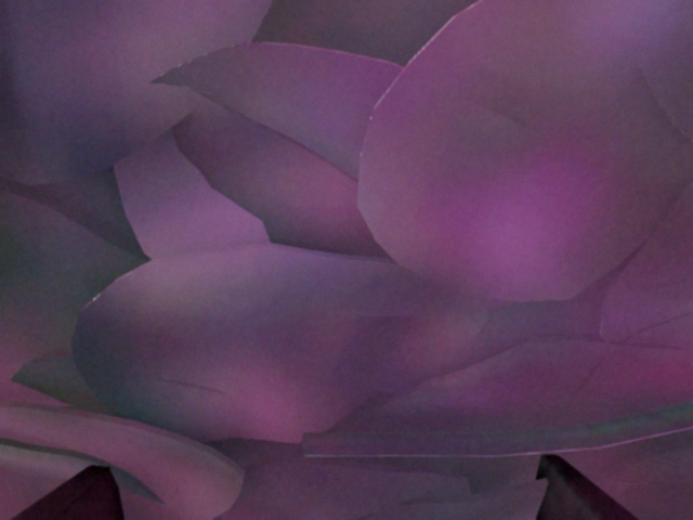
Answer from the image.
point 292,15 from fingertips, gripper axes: 0.005m to the left / 0.078m up / 0.009m forward.
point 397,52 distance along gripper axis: 0.009m.
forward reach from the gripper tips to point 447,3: 0.008m.
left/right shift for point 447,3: 0.016m to the right.
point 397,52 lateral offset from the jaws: 0.010m to the right.
